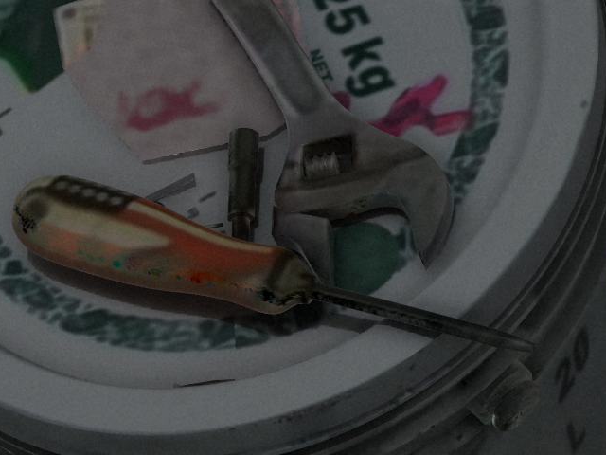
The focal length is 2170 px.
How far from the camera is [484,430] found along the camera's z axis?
0.835 meters

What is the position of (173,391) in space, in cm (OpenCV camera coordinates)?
(-4.5, 5.7, 76.0)

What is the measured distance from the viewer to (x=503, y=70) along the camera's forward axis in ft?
2.665

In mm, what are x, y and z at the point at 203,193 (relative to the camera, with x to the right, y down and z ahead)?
(-38, -13, 824)

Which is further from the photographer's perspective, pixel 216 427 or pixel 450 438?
pixel 450 438

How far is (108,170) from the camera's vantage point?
0.840 meters

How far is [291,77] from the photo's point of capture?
32.38 inches

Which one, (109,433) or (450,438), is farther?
(450,438)

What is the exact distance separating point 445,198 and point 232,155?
87 mm

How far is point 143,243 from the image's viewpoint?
77.5 centimetres

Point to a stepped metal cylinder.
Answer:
(240,212)

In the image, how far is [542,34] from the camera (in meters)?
0.809

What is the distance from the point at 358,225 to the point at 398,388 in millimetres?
71

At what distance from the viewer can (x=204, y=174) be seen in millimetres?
829

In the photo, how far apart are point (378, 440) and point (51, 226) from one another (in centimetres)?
14.2

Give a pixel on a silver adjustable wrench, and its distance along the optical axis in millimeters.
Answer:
[316, 186], 794 millimeters

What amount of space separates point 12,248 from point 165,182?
0.207ft

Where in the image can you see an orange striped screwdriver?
(122, 247)

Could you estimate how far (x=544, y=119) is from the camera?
78.1 cm

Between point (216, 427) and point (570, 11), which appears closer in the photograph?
point (216, 427)
